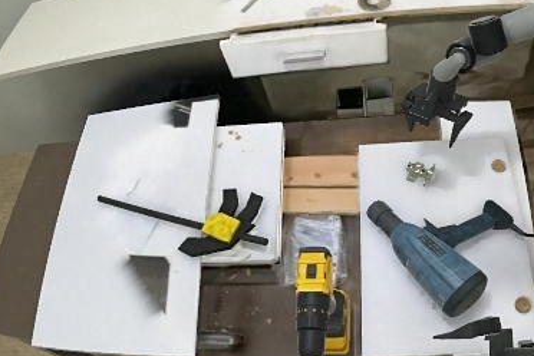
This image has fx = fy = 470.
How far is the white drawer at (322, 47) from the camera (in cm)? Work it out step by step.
True size ≈ 42.1 cm
Edges: (224, 56), (388, 41)
Size in pixels = √((388 − 224)² + (56 − 41)²) = 165 px
Depth = focal length × true size / size in pixels = 470 × 42.1 / 165 = 119.9 cm
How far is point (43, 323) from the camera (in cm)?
83.8
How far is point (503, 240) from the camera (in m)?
0.883
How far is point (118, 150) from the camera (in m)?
1.112
